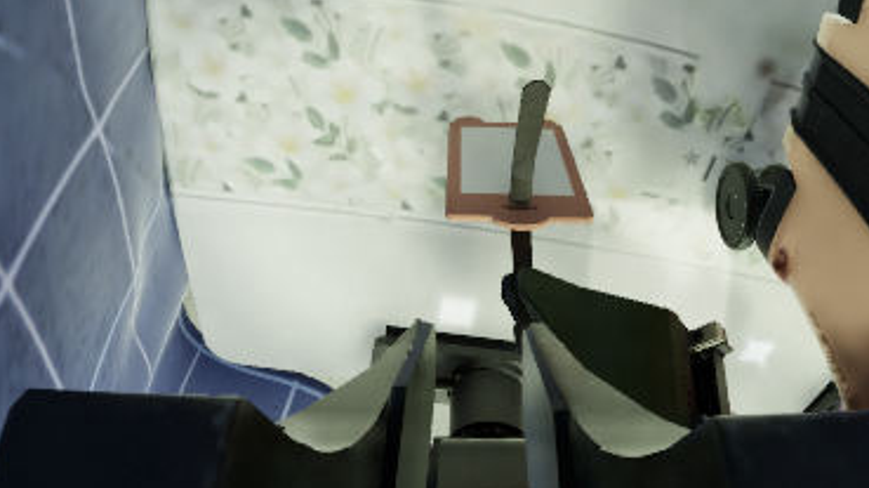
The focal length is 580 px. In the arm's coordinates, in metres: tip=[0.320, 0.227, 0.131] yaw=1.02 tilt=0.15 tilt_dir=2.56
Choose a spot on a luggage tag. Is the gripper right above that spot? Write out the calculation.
Luggage tag: at (505, 185)
Going straight down, the gripper lands at: (475, 30)
Error right in the picture ≈ 0.014 m
Error up in the picture ≈ -0.044 m
Picture right, in the arm's axes = (cos(yaw), sin(yaw)) = (cos(1.02), sin(1.02)) = (0.523, 0.852)
Picture up, in the arm's axes = (-sin(yaw), cos(yaw)) = (-0.852, 0.523)
Move = error right × picture right + error up × picture up = 0.014 × (0.523, 0.852) + (-0.044) × (-0.852, 0.523) = (0.045, -0.011) m
Goal = tip + move = (0.320, 0.227) + (0.045, -0.011) = (0.365, 0.216) m
Distance to move = √(0.045² + (-0.011)²) = 0.046 m
Lined up (within 0.02 m)? 0.046 ≥ 0.02, so no
